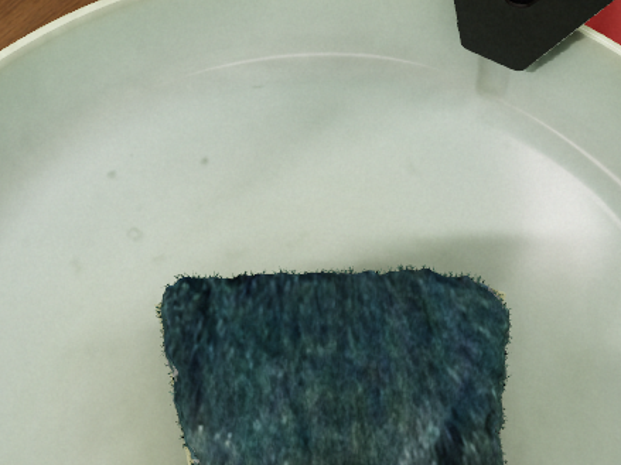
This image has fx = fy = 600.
From the camera's point of view, is point x=170, y=273 or point x=351, y=363 farther away?
Answer: point x=170, y=273
From the camera's point of view, is point x=232, y=224 or point x=433, y=447 farther away?
Answer: point x=232, y=224
Report the point-to-point distance between point x=351, y=363 and point x=232, y=224. [meters] Just the number.
Answer: 0.05
Find the distance between point x=542, y=38 and the camera. [meters] Just the number.
Answer: 0.11
I'd like the distance from the camera to point x=115, y=40. [meters] Just the number.
Answer: 0.13
